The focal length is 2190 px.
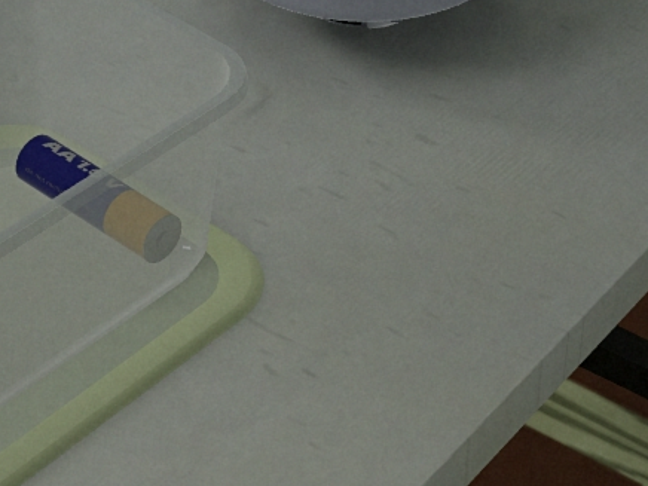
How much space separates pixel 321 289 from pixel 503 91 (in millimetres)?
99

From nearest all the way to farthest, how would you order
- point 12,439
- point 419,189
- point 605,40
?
point 12,439 → point 419,189 → point 605,40

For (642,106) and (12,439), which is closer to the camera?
(12,439)

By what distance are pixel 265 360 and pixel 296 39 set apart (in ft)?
0.446

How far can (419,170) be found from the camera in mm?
602

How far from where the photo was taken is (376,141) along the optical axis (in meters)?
0.612

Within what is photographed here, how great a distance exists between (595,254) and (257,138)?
102 millimetres

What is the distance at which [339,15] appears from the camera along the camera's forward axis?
614mm

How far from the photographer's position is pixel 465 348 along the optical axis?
0.549 metres

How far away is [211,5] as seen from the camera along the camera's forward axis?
0.661 meters

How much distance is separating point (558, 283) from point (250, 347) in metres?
0.083

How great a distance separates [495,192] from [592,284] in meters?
0.043

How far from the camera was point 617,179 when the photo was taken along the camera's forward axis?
0.600 meters

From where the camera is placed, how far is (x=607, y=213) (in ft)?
1.932

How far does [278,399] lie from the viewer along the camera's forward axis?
0.536 meters

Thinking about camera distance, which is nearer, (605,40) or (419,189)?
(419,189)

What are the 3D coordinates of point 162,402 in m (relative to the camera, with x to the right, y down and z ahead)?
(-0.039, 0.039, 0.535)

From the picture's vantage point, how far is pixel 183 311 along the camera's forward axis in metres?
0.555

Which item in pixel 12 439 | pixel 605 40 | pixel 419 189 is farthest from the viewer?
pixel 605 40

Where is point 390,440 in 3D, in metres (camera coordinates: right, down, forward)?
(0.016, 0.047, 0.525)

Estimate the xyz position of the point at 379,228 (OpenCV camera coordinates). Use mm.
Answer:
(15, -4, 584)

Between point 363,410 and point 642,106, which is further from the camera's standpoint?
point 642,106
